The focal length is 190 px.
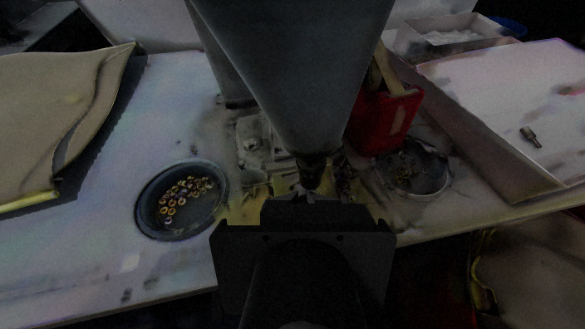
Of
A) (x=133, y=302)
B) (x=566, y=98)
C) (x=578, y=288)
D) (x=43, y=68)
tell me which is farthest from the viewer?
(x=578, y=288)

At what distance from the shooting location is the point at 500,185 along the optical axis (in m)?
0.241

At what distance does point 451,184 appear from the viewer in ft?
0.821

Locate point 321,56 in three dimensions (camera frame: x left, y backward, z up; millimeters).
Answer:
(-12, -75, 41)

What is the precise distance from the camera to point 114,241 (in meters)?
0.239

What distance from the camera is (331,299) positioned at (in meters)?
0.073

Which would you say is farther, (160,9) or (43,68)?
(160,9)

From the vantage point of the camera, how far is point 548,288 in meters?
0.393

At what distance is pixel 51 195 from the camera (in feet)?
0.839

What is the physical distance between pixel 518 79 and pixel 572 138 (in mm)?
125

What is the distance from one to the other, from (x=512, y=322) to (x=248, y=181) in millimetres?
562

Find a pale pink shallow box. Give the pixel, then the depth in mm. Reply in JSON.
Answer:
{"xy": [532, 178], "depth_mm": 206}

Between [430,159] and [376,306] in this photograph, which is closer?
[376,306]

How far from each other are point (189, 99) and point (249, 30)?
38.0cm

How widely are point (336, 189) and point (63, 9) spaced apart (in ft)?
3.412

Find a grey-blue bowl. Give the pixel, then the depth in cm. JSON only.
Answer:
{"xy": [147, 221], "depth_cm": 25.5}

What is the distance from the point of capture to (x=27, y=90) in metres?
0.348

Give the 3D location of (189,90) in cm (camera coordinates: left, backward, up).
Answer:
(20.4, -40.6, 14.9)

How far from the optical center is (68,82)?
0.368m
